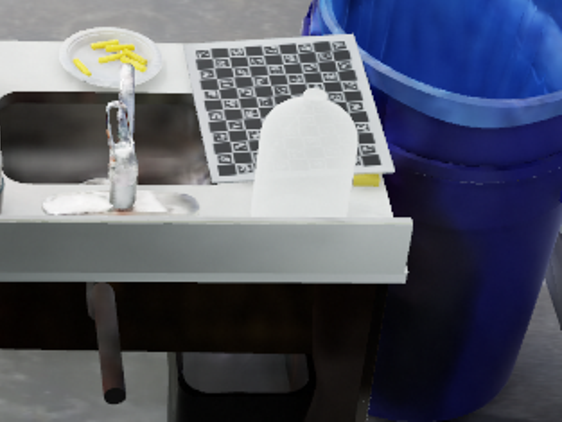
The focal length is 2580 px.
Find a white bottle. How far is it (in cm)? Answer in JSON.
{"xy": [302, 160], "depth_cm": 406.8}
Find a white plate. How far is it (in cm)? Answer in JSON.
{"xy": [101, 74], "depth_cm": 453.1}
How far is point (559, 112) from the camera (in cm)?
465.8
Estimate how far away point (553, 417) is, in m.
5.196
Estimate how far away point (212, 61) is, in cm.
456.8
